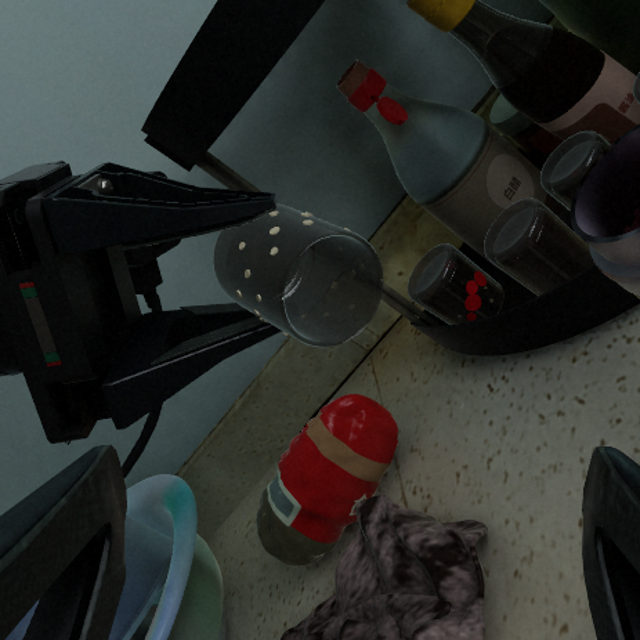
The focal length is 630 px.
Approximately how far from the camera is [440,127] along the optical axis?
457 millimetres

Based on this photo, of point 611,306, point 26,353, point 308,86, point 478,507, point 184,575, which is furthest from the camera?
point 308,86

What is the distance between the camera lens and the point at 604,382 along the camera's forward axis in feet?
1.314

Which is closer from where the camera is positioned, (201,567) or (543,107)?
(543,107)

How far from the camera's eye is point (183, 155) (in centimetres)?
47.1

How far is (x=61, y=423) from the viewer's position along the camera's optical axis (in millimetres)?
257

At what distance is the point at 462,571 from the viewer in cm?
40.0

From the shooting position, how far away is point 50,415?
0.827 ft

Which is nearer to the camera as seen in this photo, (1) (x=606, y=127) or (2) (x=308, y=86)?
(1) (x=606, y=127)

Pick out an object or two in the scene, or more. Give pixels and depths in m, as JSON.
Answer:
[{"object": "small glass", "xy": [322, 277], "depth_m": 0.268}]

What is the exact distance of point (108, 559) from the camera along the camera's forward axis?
104mm

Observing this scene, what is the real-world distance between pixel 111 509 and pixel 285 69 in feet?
1.795

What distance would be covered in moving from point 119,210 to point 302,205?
0.431 metres

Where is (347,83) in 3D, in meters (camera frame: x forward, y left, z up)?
(0.455, -0.021, 0.178)

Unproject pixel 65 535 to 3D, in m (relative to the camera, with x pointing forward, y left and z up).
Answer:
(0.092, 0.034, -0.029)

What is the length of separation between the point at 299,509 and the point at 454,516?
13.4 cm

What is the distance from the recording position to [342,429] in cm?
52.5

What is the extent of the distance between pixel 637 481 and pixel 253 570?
631 millimetres
